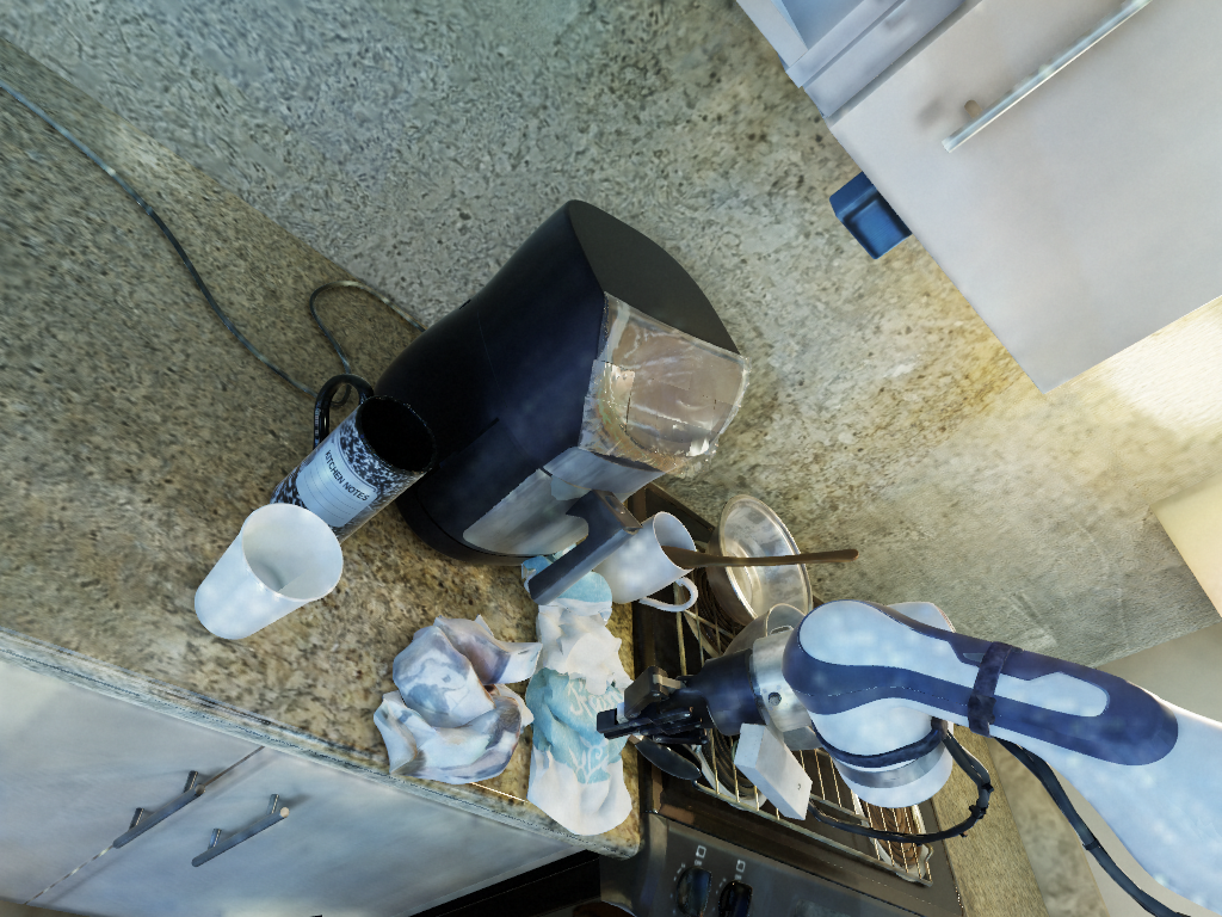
Before I do anything, I need to know how wide the white paper cup at <267, 565> is. Measure in centimeters. Answer in JSON.
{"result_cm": 8.3}

I'm wondering how far the black speckled mug at <340, 469> is from the white paper cup at <267, 565>. Measure in centimeters. Answer in JSON.
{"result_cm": 10.6}

Measure the white paper cup at <267, 565> for me, longest side. Measure in centimeters. Answer in JSON.
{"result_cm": 12.6}

What distance separates the stove control knob at <691, 888> from the brown spatula at <692, 557>? Measure in centimeters. Answer in JSON.
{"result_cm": 39.7}

